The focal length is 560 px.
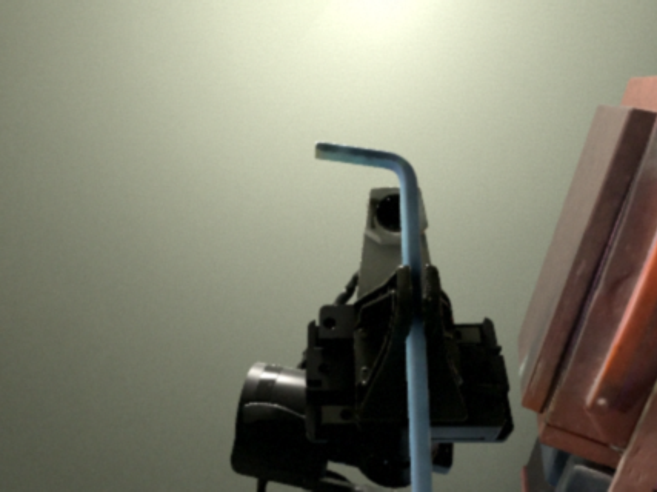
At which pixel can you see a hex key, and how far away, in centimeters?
[386,162], 24.3 centimeters

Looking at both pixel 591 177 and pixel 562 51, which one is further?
pixel 562 51

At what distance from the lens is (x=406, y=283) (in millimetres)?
217

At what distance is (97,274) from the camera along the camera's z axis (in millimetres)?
1788

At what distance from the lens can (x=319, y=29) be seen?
1.40 meters

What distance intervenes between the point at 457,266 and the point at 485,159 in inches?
11.22

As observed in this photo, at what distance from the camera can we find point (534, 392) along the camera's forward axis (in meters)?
0.90

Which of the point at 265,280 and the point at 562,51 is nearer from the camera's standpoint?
the point at 562,51

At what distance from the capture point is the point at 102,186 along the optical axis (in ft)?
5.57

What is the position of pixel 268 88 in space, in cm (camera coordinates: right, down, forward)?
(-15.9, -41.8, 147.6)

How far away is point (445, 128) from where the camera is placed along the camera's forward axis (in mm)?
1383

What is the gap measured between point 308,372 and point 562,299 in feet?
2.21

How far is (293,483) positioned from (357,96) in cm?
120.4

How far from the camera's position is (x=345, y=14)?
1.38m

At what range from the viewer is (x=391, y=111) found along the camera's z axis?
140.7 centimetres

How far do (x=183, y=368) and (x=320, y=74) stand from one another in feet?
3.33

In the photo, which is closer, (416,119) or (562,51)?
(562,51)

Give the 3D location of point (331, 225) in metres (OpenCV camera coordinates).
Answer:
(0.008, -0.057, 1.529)
